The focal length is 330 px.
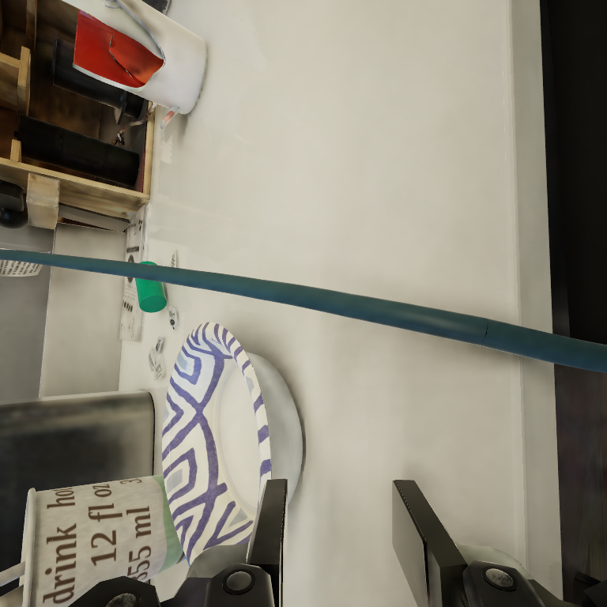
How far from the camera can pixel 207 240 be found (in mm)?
313

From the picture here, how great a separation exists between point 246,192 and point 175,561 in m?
0.285

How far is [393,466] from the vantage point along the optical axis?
141 millimetres

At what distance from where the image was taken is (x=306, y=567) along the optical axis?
178mm

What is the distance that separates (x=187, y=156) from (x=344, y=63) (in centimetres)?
24.7

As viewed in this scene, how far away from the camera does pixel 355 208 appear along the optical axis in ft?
0.556

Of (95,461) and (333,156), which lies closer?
(333,156)

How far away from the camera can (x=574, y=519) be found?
186mm

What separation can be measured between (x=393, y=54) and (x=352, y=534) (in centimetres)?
22.7

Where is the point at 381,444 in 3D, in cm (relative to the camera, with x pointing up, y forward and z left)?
(-6.2, 14.7, -3.4)

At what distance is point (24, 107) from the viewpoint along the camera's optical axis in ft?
1.446

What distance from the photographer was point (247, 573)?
0.202 feet

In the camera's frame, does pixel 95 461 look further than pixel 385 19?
Yes

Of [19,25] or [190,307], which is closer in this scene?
[190,307]

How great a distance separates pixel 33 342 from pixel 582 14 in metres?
0.669

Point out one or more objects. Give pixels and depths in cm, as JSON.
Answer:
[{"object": "black cylinder", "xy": [116, 161], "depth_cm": 49.0}, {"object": "dark blue tube", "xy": [394, 313], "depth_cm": 10.6}]

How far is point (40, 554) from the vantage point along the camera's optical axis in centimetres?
19.4

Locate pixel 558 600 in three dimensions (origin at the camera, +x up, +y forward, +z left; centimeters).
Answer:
(-5.6, 6.3, -4.8)
